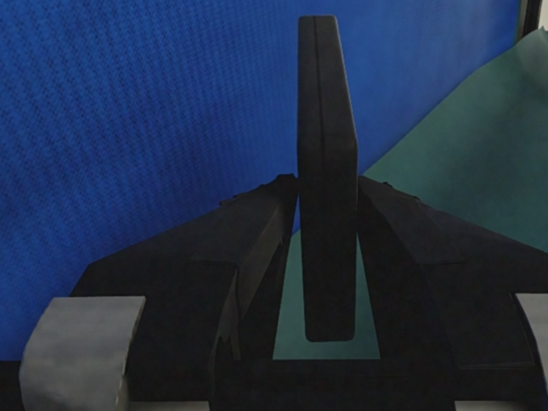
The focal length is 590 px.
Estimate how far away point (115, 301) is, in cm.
8.9
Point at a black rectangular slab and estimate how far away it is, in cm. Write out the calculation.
Location: (324, 115)
Endpoints: (298, 178), (357, 178)
Size in the image = 357 - 298 = 59 px
Physical size ≈ 1.4 cm
Depth = focal length * physical size / size in the image = 590 * 1.4 / 59 = 14.0 cm
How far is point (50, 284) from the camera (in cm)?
19.3
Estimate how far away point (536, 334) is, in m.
0.082
